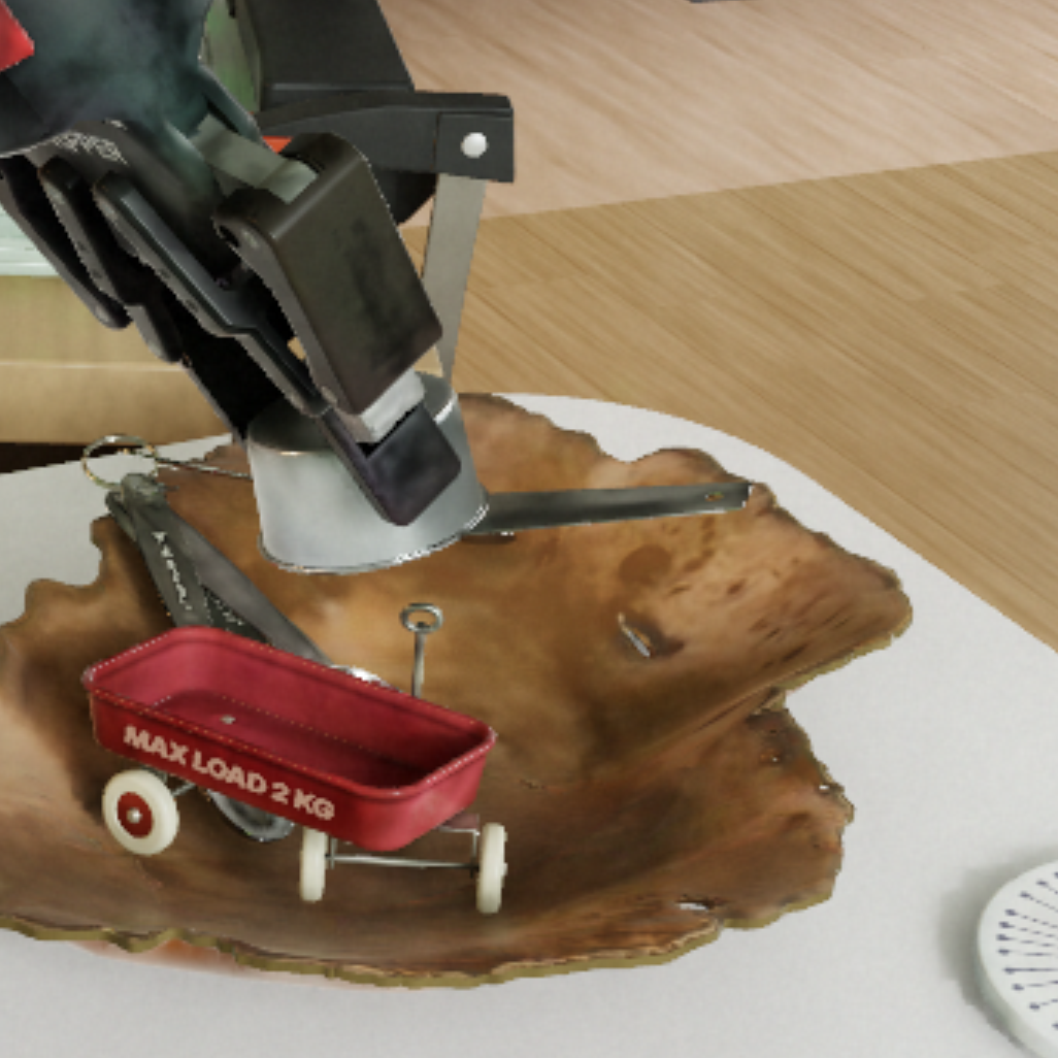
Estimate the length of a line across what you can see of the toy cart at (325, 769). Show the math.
Physical size ≈ 9.8 cm
Edges: (105, 791), (488, 754)
Size in the image = √((488 - 105)² + (791 - 754)²) = 385 px
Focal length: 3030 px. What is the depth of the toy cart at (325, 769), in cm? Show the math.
Depth = focal length × physical size / size in the image = 3030 × 9.8 / 385 = 77.1 cm
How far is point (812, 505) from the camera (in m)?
1.015
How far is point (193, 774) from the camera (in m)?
0.739
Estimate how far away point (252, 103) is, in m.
1.174
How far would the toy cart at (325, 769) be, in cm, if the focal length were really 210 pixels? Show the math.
Depth = focal length × physical size / size in the image = 210 × 9.8 / 385 = 5.3 cm
